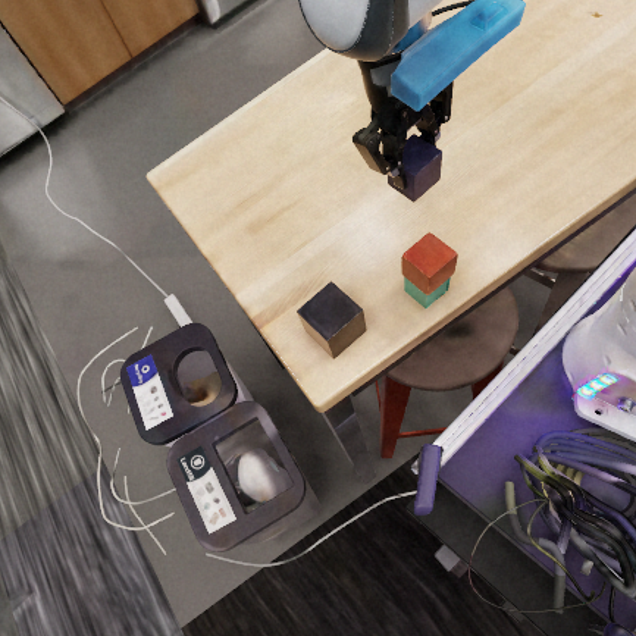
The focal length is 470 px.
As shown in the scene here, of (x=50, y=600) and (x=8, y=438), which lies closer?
(x=50, y=600)

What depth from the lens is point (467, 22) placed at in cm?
47.8

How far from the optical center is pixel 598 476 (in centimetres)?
53.9

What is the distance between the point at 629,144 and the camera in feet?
2.52

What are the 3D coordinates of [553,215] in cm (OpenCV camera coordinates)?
(34.0, -14.5, 73.6)

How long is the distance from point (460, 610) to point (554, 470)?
106.1cm

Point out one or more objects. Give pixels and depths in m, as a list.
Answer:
- orange block (425,256): 0.631 m
- dark blue block (425,162): 0.622 m
- black block (344,316): 0.640 m
- black waste bin (169,378): 1.250 m

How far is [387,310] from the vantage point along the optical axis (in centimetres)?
70.9

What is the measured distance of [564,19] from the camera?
0.91m

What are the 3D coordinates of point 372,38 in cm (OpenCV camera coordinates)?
(3.7, -19.9, 36.6)

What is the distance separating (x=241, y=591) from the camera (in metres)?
1.44

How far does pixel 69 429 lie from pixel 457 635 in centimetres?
157.3

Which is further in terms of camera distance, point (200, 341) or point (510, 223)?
point (200, 341)

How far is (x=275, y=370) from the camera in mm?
1785

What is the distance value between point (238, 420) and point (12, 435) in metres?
1.30

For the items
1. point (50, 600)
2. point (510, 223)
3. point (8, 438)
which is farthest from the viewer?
point (8, 438)

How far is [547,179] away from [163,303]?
5.320ft

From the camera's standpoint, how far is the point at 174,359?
4.183 feet
